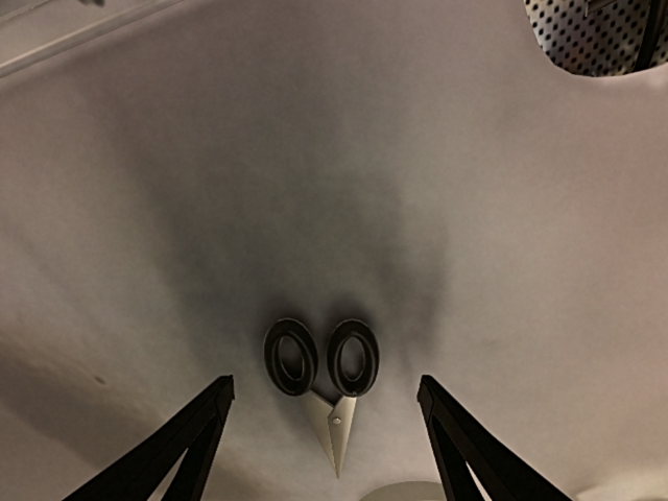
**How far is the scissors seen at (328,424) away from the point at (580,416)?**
Close to 0.177 m.

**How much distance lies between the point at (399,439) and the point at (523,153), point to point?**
It's about 0.196 m.

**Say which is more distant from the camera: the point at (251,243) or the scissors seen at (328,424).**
The scissors seen at (328,424).

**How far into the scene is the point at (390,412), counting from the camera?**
Roughly 0.145 m from the viewpoint.

